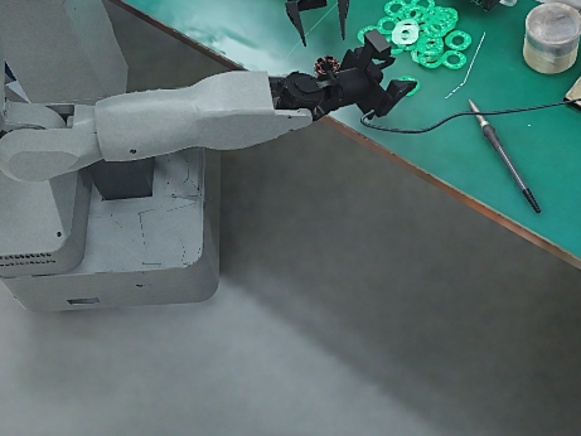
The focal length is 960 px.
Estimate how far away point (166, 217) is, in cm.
218.1
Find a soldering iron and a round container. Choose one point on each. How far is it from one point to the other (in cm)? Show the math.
Soldering iron: at (514, 173), depth ≈ 150.7 cm
Round container: at (547, 28), depth ≈ 158.7 cm
Gap across the image ≈ 25.0 cm
Depth gap = 158.7 − 150.7 = 8.0 cm
Distance = √(gap across the image² + depth gap²) = √(25.0² + 8.0²) = 26.2 cm
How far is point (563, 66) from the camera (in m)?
1.59
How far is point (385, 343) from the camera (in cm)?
217.3
